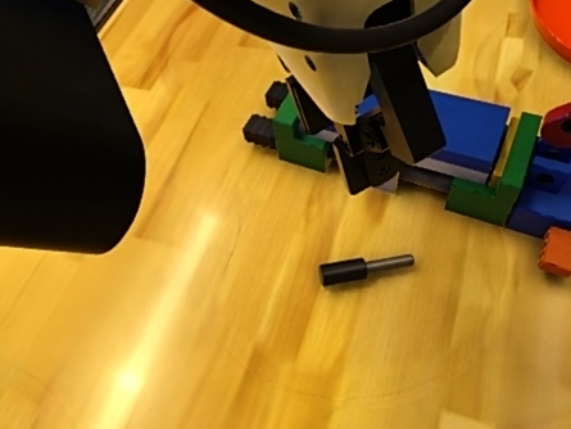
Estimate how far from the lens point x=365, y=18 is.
Roughly 12.9 cm
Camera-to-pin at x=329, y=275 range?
Roughly 37.5 cm
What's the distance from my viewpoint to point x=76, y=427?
Roughly 35.0 cm
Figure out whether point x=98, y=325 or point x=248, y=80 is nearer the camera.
Point x=98, y=325
